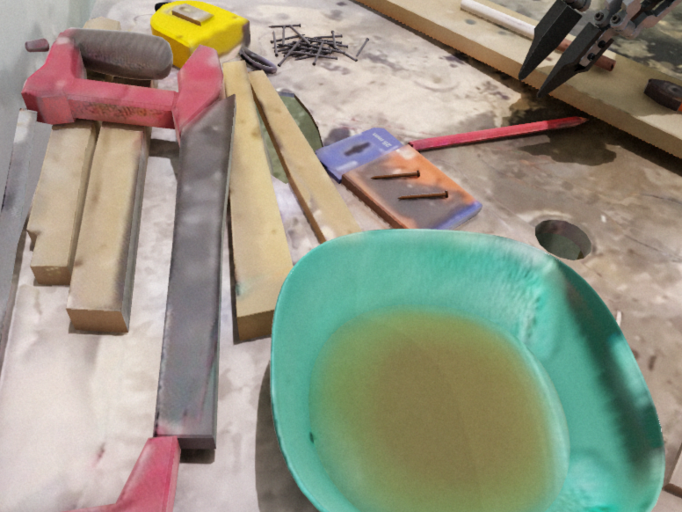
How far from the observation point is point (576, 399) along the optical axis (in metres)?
0.305

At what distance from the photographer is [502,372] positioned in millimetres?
320

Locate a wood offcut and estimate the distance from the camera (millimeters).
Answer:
[95,260], 338 millimeters

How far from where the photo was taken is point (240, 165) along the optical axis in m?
0.401

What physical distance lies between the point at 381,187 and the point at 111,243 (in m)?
0.184

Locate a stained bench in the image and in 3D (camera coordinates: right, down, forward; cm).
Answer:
[567, 231], at (16.5, -1.8, 43.9)

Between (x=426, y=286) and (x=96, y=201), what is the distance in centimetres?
20.9

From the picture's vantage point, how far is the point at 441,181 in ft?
1.423

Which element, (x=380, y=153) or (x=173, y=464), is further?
(x=380, y=153)

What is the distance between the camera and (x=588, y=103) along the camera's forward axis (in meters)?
0.501

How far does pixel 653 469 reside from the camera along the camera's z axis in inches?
9.83

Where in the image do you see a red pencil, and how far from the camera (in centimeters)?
(442, 140), 46.9 centimeters

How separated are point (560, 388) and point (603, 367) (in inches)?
1.07

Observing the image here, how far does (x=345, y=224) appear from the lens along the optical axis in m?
0.393

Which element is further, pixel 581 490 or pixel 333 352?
pixel 333 352

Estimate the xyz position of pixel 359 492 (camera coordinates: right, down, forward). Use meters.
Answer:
(0.008, 0.105, 0.268)

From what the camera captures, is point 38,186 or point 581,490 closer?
point 581,490

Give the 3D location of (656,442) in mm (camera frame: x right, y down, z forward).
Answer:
(134, 79, 256)

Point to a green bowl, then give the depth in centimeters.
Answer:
[369, 365], 31.3 centimeters

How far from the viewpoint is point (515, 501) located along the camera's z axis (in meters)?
0.274

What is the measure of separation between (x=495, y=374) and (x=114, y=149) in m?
0.285
